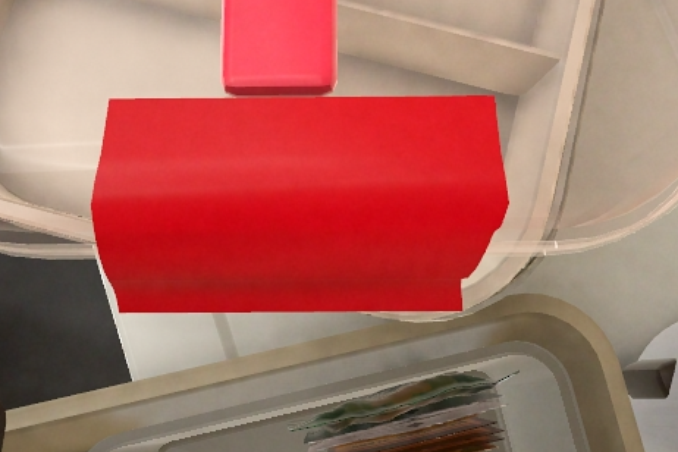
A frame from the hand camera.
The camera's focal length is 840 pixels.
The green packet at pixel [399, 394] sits 14.5 cm from the gripper's fingertips.
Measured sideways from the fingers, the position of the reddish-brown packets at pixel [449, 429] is 3.2 cm right.
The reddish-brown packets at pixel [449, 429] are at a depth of 25.4 cm.
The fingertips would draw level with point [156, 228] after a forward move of 3.5 cm.
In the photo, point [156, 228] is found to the left of the gripper.
